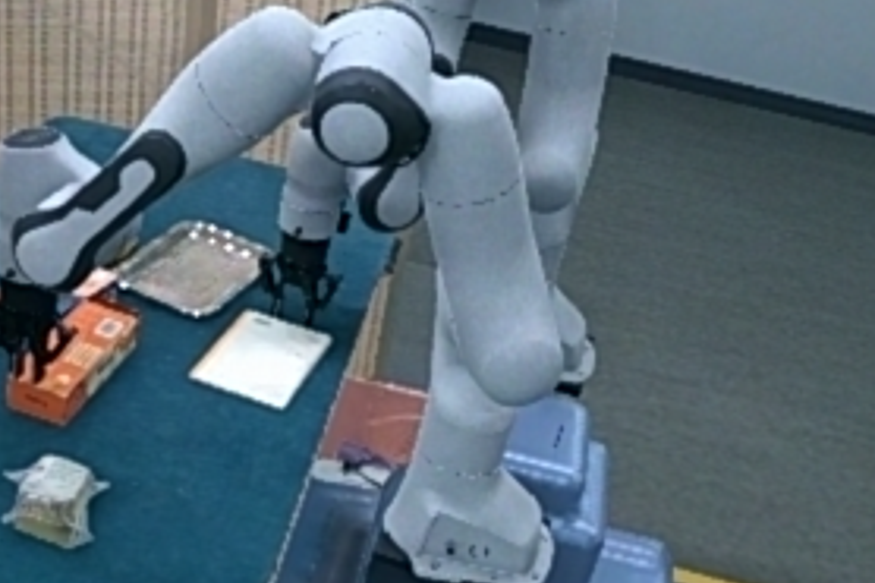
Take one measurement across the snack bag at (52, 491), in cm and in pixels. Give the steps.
Real span ~ 10.4 cm
Edge pixels: (37, 538), (63, 460)
Span in pixels = sqrt((63 - 37)**2 + (538 - 460)**2) = 82 px
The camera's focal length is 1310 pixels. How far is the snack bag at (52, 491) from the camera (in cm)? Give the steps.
Distance = focal length * real span / span in pixels = 1310 * 10.4 / 82 = 166.1 cm
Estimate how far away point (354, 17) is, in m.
1.351
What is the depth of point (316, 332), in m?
2.069
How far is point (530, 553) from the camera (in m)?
1.658
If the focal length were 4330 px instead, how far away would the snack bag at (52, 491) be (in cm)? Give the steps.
Distance = focal length * real span / span in pixels = 4330 * 10.4 / 82 = 549.2 cm
